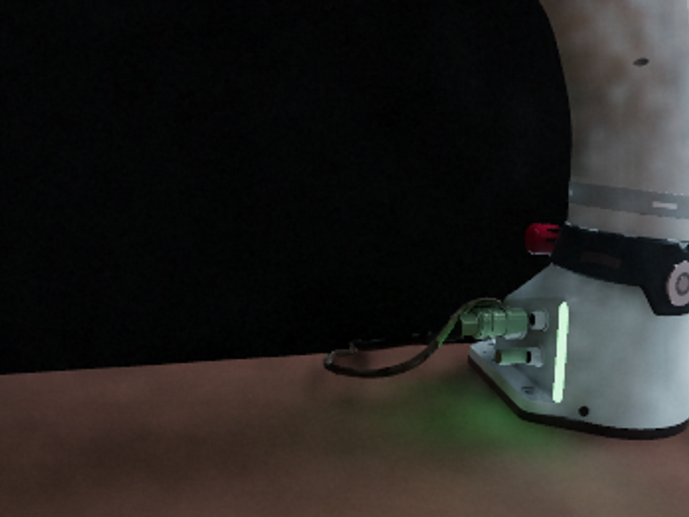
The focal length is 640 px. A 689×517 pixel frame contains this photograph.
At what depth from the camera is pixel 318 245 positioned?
1.972 feet

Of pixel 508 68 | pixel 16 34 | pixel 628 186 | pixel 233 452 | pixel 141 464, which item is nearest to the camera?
pixel 141 464

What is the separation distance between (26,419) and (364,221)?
0.352 metres

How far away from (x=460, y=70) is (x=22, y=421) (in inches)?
20.25

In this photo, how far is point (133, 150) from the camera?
0.531 m

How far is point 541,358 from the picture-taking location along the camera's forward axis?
48.6 centimetres

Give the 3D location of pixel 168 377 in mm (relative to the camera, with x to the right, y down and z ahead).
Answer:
(-152, 101, 530)

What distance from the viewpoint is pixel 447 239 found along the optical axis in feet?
2.111

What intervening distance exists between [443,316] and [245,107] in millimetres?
289

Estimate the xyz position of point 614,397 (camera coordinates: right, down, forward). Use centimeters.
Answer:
(20.0, 9.9, 43.3)

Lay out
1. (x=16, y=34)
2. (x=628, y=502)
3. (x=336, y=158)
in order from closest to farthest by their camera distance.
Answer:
1. (x=628, y=502)
2. (x=16, y=34)
3. (x=336, y=158)

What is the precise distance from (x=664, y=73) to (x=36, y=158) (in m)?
0.494

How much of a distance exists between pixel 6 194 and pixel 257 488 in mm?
342

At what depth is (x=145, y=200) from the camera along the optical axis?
0.541m

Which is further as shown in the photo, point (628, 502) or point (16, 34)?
point (16, 34)

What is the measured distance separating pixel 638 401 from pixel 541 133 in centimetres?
34.0

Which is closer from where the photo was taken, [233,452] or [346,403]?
[233,452]

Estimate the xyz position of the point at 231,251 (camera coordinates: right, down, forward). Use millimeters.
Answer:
(-102, -7, 576)

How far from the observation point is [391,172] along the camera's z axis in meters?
0.621

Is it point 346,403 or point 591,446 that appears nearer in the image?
point 591,446

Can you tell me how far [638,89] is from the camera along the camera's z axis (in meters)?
0.399

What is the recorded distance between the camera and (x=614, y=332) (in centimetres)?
43.5

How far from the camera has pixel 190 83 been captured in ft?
1.793
